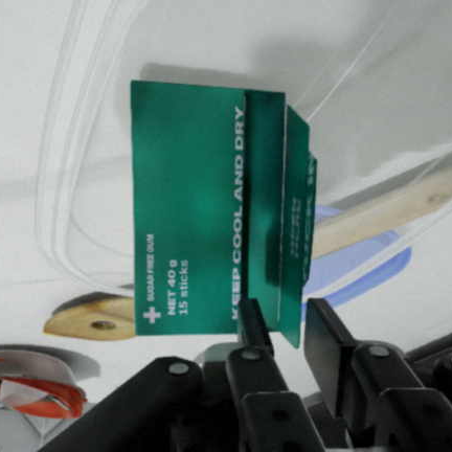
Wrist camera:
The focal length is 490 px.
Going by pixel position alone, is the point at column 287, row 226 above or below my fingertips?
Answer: In the photo, the point at column 287, row 226 is above the fingertips.
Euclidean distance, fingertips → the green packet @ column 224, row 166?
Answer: Something like 0.058 meters.
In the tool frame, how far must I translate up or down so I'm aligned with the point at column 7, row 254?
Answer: You'd move 0.016 meters down.
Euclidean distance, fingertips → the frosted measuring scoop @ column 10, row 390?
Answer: Something like 0.364 meters.
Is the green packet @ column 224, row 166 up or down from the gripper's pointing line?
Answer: You'd move up.
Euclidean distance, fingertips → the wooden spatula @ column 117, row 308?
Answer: Something like 0.181 meters.
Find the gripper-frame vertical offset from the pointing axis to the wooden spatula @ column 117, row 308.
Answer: Move 0.060 meters down.
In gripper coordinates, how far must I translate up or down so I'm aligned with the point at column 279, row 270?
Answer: You'd move 0.010 meters up.
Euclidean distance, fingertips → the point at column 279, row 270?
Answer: Something like 0.028 meters.
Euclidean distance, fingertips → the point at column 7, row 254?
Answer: Something like 0.192 meters.
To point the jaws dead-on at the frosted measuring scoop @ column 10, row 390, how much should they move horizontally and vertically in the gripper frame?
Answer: Shift 0.193 meters left and 0.183 meters down.
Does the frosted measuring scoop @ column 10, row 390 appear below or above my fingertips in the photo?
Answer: The frosted measuring scoop @ column 10, row 390 appears below the fingertips in the photo.
